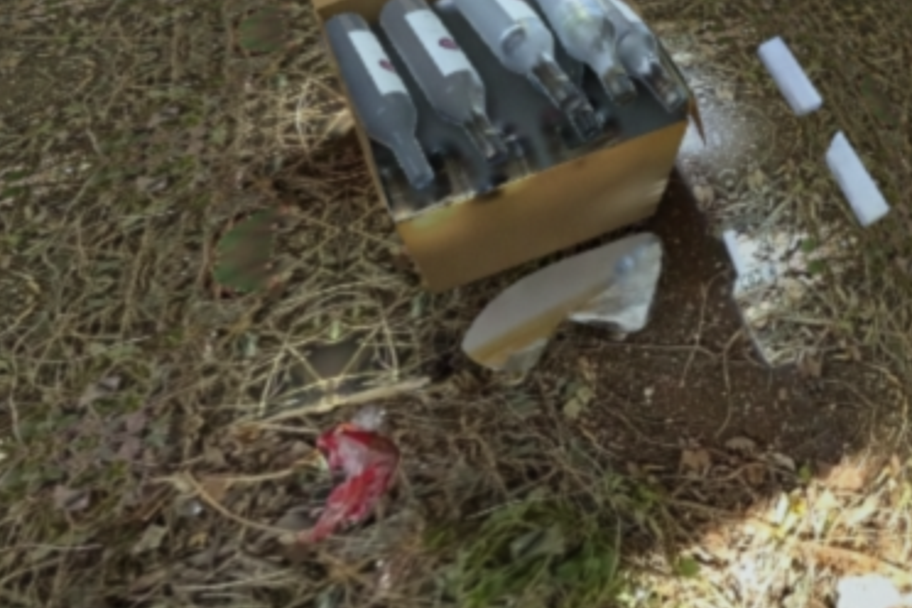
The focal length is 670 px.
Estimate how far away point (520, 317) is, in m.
1.057
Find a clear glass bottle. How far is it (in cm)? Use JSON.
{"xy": [376, 114], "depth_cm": 81.7}
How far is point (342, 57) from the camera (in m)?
0.866
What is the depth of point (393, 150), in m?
0.826
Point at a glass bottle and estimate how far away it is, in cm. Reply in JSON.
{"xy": [454, 84], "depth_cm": 80.1}
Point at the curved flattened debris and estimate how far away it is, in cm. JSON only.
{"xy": [525, 317], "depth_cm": 105.5}
